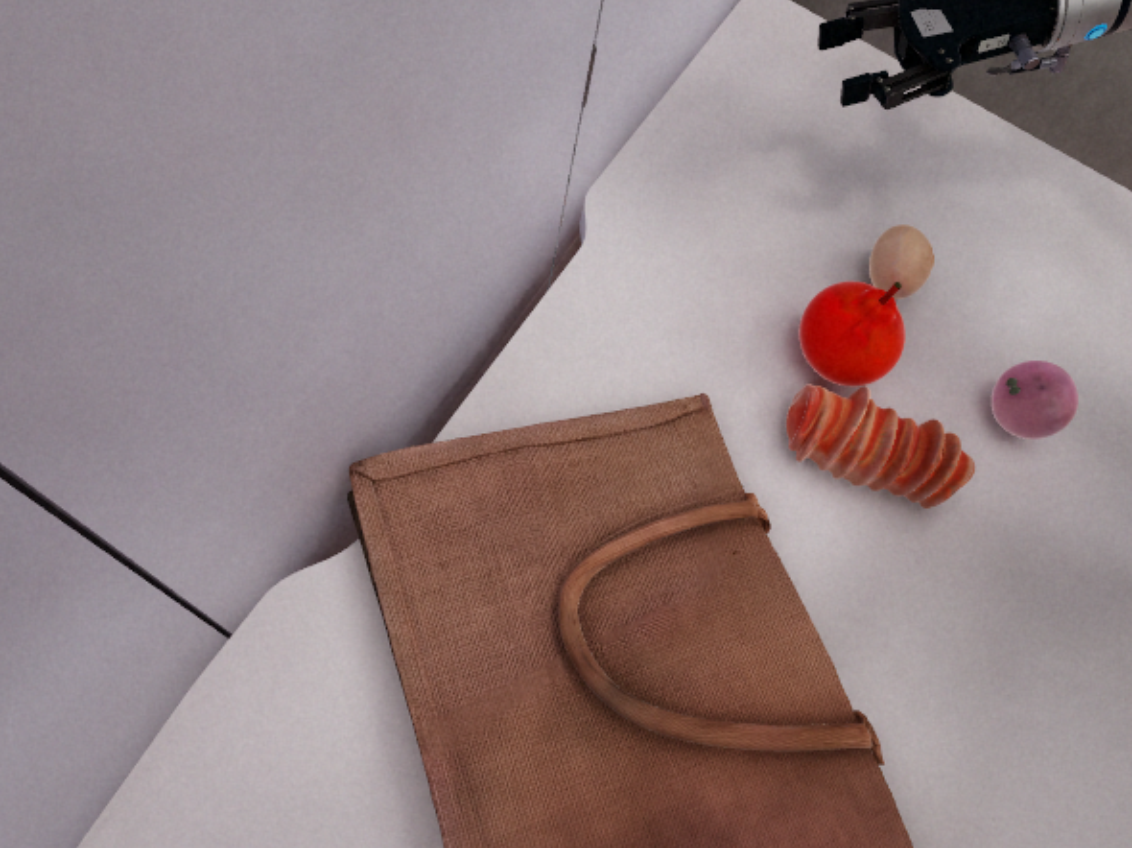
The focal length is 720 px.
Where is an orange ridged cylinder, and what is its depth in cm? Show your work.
Pixel: (868, 444)
Endpoints: (790, 404), (963, 485)
Size in pixels = sqrt((963 - 790)**2 + (485 - 404)**2) = 191 px
True size ~ 13.8 cm
Depth = focal length * true size / size in pixels = 720 * 13.8 / 191 = 52.0 cm
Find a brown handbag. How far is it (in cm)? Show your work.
Pixel: (701, 705)
Endpoints: (437, 818), (851, 705)
Size in pixels = sqrt((851 - 437)**2 + (818 - 705)**2) = 429 px
True size ~ 25.2 cm
Depth = focal length * true size / size in pixels = 720 * 25.2 / 429 = 42.3 cm
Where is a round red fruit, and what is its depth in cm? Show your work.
Pixel: (835, 323)
Endpoints: (798, 333), (905, 333)
Size in pixels = 905 - 798 = 107 px
True size ~ 7.9 cm
Depth = focal length * true size / size in pixels = 720 * 7.9 / 107 = 53.2 cm
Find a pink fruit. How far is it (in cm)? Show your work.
Pixel: (1035, 407)
Endpoints: (1035, 361), (1035, 438)
Size in pixels = 438 - 361 = 77 px
True size ~ 6.2 cm
Depth = focal length * true size / size in pixels = 720 * 6.2 / 77 = 58.0 cm
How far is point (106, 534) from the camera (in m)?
0.267
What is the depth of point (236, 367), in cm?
28.5
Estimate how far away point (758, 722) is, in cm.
43.8
